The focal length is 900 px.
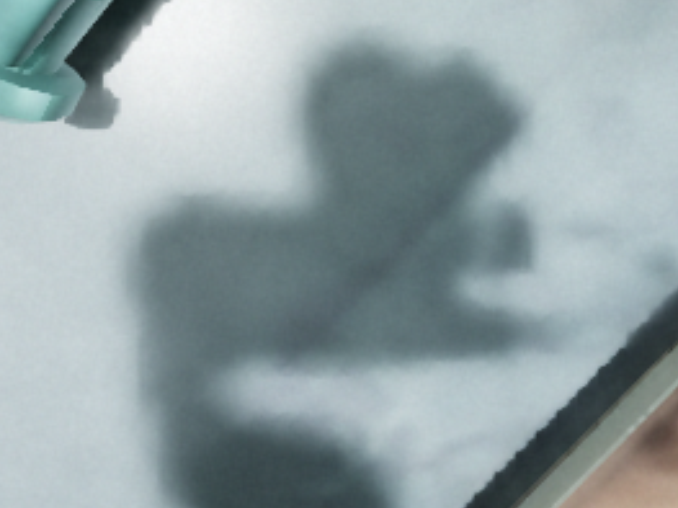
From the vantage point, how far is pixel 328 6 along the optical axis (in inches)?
25.37

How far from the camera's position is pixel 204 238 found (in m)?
0.669

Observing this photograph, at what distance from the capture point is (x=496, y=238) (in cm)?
68.2

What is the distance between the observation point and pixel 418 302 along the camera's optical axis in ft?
2.257

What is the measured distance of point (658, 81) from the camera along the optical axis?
0.667 metres

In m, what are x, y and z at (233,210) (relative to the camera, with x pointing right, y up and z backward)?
(-0.070, 0.028, -0.666)

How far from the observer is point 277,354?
688 millimetres

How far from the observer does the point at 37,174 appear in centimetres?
65.4

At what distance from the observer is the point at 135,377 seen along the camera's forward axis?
68.4cm

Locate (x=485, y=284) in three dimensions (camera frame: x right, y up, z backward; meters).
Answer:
(0.116, -0.025, -0.689)

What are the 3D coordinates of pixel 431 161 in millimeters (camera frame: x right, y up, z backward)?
(71, 67, -668)

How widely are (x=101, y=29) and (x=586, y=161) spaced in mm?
347

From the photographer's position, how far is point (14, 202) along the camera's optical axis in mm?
656
